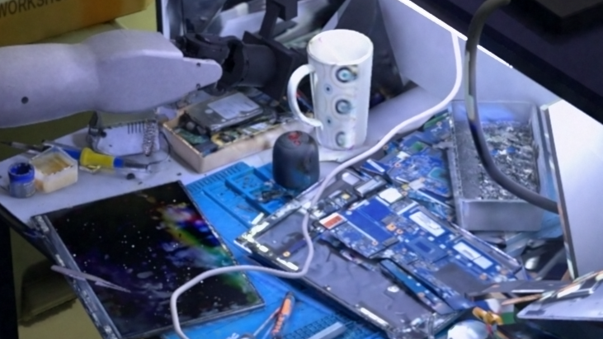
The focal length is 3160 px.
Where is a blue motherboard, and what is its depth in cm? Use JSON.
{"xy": [398, 222], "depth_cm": 412.1}
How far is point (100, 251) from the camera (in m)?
4.15
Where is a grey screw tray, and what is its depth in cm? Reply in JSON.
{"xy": [523, 210], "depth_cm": 409.2}
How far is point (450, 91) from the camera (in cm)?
442.4
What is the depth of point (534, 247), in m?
4.11
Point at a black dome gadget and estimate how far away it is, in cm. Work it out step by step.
Position in the image: (303, 153)
Endpoints: (296, 130), (296, 190)
Size in pixels = 190 - 130 = 60 px
True size ~ 8.2 cm
Distance = focal length * true size / size in pixels = 3160 * 8.2 / 60 = 431.9 cm
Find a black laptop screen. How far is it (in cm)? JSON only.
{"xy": [158, 242], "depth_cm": 416.3}
